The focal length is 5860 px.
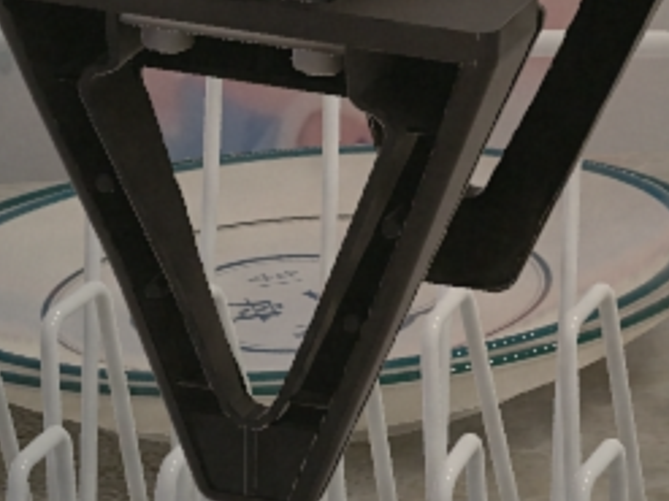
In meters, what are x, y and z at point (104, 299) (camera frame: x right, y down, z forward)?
(-0.044, 0.009, 1.115)

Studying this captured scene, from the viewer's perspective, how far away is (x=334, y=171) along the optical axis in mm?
1166

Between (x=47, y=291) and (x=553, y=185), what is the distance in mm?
543

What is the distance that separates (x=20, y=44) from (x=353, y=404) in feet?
0.207

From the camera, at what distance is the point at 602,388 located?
1320 mm

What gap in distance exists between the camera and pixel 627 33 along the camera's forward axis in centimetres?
82.0

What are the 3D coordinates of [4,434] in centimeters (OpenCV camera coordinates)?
(-6.4, 3.6, 114.1)

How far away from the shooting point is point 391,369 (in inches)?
49.41

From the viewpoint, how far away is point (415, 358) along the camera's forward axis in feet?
4.122

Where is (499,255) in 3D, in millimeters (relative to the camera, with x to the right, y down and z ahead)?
(24, 1, 835)

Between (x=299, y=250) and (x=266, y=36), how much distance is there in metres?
0.678

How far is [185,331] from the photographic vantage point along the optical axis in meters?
0.748

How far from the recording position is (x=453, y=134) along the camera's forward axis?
2.331 feet

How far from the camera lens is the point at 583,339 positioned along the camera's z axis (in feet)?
4.147

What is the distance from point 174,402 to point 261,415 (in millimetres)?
11

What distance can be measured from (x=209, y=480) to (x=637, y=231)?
0.609 metres

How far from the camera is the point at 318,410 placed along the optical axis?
74.5cm
